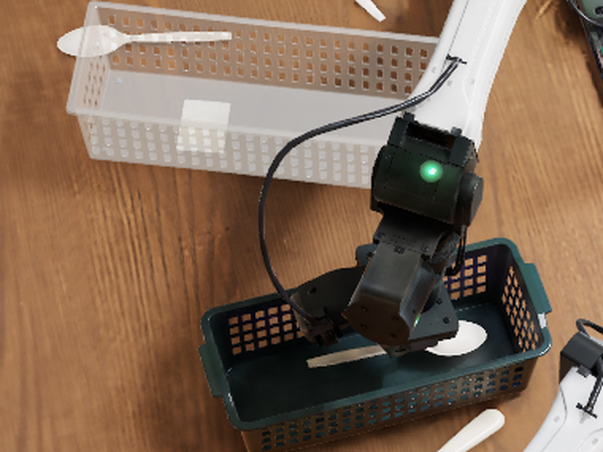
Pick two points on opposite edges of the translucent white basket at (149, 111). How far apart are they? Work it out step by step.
Physical size ≈ 14.4 cm
Edge pixels: (241, 174), (258, 19)
Size in pixels = √((258 − 241)² + (174 − 19)²) = 156 px
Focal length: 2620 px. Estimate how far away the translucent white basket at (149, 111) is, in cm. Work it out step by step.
Distance from the camera = focal length × physical size / size in pixels = 2620 × 14.4 / 156 = 241.8 cm
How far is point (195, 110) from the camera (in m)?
2.501
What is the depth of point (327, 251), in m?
2.434
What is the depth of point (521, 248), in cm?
243.7
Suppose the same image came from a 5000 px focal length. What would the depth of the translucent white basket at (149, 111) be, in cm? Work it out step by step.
Distance from the camera = focal length × physical size / size in pixels = 5000 × 14.4 / 156 = 461.5 cm
